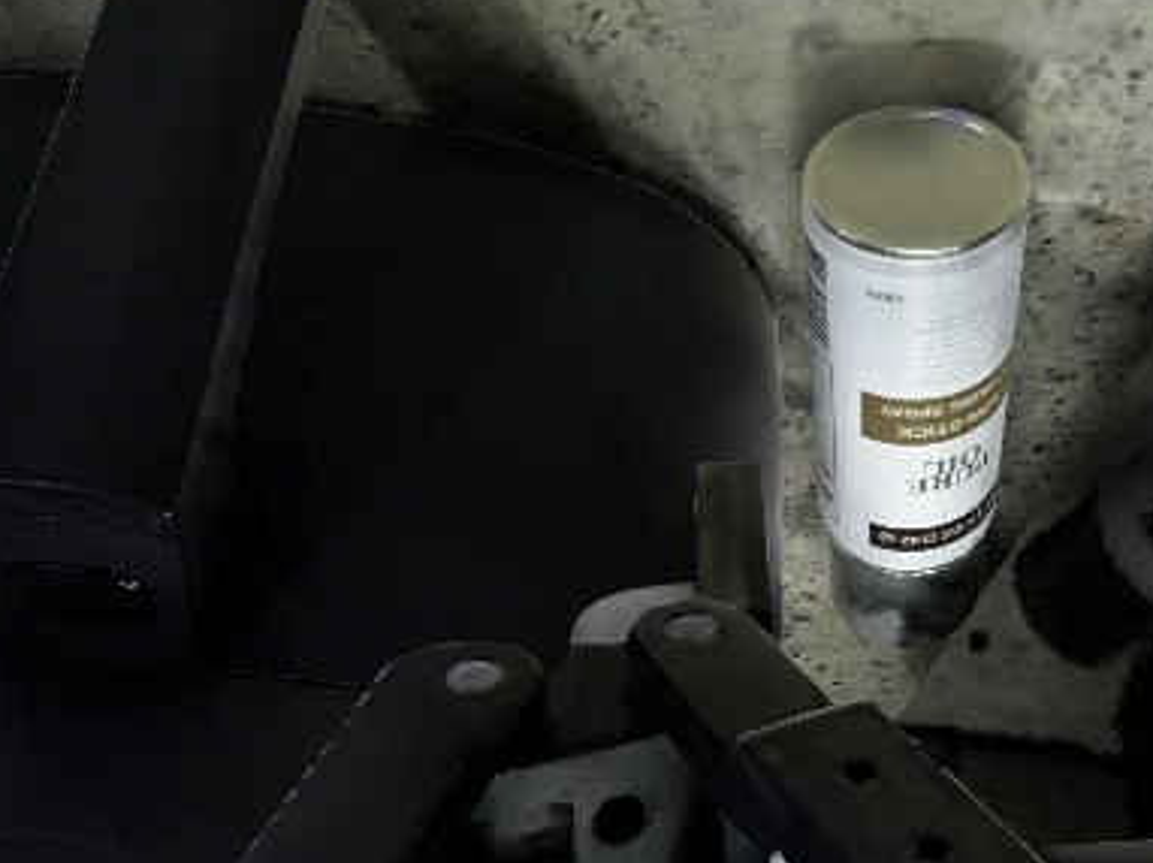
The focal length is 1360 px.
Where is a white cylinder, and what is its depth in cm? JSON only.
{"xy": [879, 297], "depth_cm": 30.5}
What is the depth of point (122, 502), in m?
0.186
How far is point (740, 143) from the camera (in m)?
0.335
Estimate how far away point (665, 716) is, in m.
0.110
